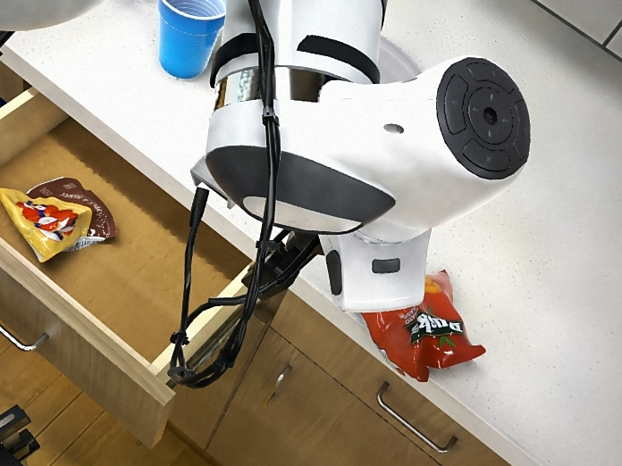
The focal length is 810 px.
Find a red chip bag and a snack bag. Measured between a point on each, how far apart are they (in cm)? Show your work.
Red chip bag: at (437, 334), depth: about 80.7 cm
Snack bag: at (60, 201), depth: about 100.2 cm
Gap in the image plane: about 45.4 cm
Depth gap = 100.2 - 80.7 = 19.5 cm
Straight-line distance = sqrt(gap in the image plane^2 + depth gap^2) = sqrt(45.4^2 + 19.5^2) = 49.4 cm
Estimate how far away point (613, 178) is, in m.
1.06
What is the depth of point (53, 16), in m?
0.28
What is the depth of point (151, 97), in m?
0.95
